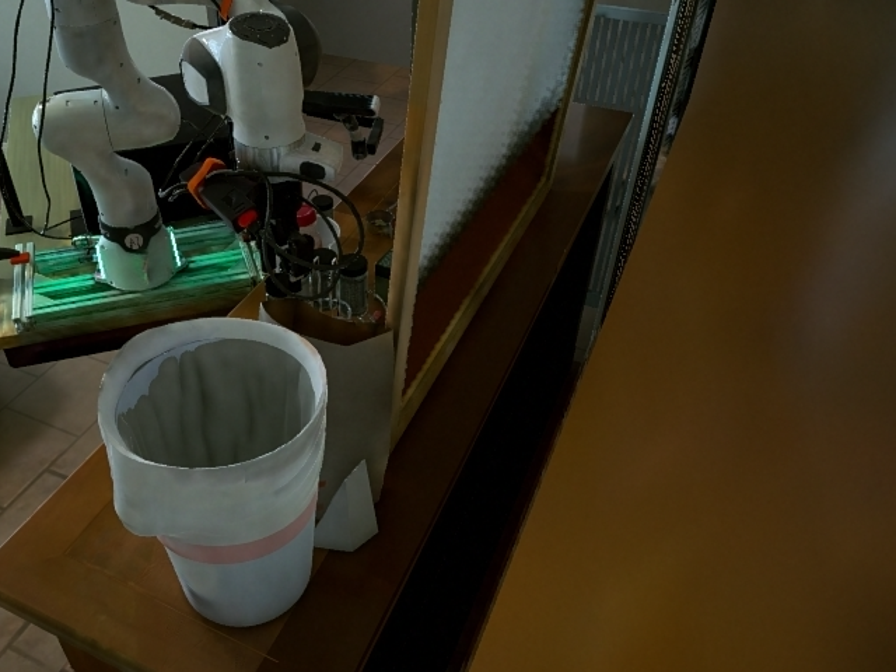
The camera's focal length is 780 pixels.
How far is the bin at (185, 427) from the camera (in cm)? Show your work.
True size ≈ 35.6 cm
Edge pixels: (200, 614), (217, 318)
Apparent size = √((217 − 200)² + (614 − 318)²) = 296 px
Distance = focal length × true size / apparent size = 780 × 35.6 / 296 = 93.8 cm
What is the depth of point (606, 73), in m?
2.375
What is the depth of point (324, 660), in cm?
91.8
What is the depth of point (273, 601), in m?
0.926
